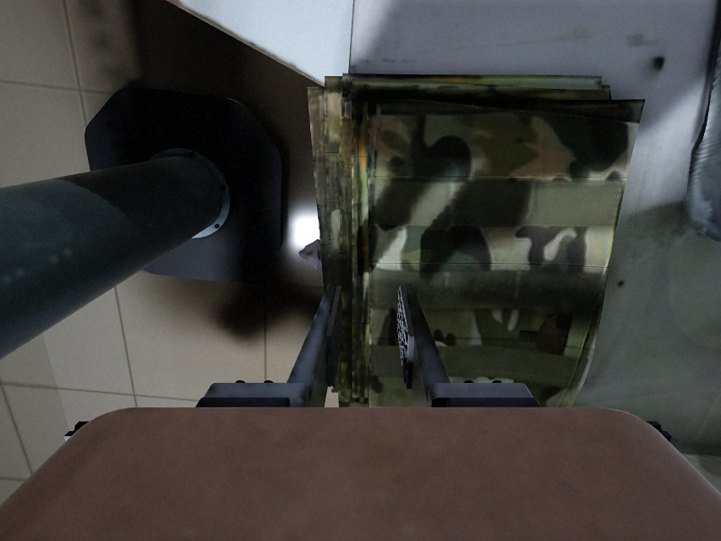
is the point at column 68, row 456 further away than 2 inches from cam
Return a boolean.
true
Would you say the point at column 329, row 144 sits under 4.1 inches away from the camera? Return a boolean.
false
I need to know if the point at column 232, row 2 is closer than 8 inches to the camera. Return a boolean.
false
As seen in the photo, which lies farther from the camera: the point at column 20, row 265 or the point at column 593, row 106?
the point at column 20, row 265
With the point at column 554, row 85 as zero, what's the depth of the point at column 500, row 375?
2.1 inches
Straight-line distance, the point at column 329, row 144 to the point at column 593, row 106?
5.1 inches
